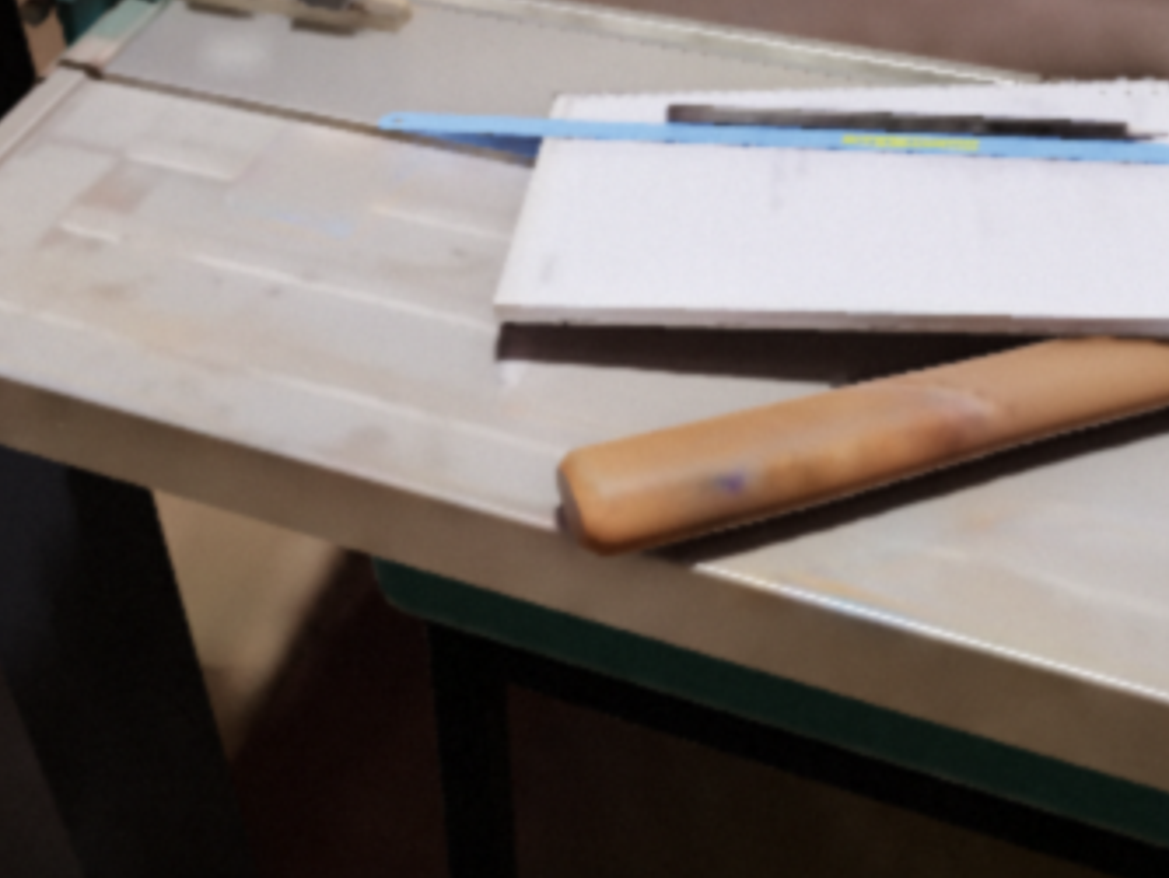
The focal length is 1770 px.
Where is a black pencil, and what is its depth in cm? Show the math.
Location: (677, 113)
Opposite edges: (665, 113), (1168, 133)
Size in pixels = √((1168 - 665)² + (133 - 113)²) = 503 px
Physical size ≈ 15.6 cm
Depth = focal length × physical size / size in pixels = 1770 × 15.6 / 503 = 54.9 cm
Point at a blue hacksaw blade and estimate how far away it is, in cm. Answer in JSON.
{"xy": [1069, 152], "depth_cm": 54.4}
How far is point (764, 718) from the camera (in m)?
0.797
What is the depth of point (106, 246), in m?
0.580
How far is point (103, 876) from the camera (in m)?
1.031
